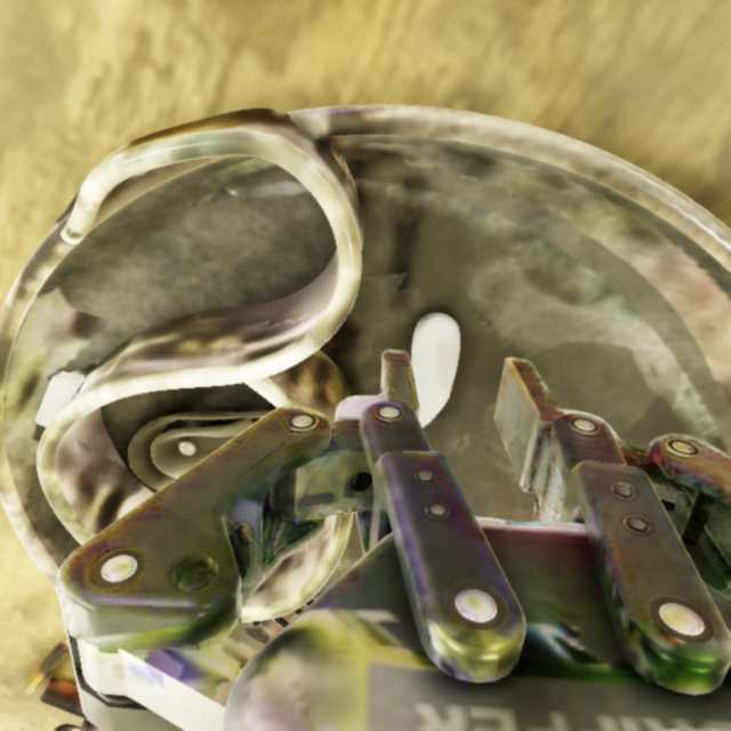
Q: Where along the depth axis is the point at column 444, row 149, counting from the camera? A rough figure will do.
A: 14 cm
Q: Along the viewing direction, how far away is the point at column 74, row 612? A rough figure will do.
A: 7 cm
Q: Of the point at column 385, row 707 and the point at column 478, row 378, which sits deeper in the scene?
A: the point at column 478, row 378
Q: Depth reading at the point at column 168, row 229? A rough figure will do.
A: 17 cm
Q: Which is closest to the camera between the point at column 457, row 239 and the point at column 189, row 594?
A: the point at column 189, row 594
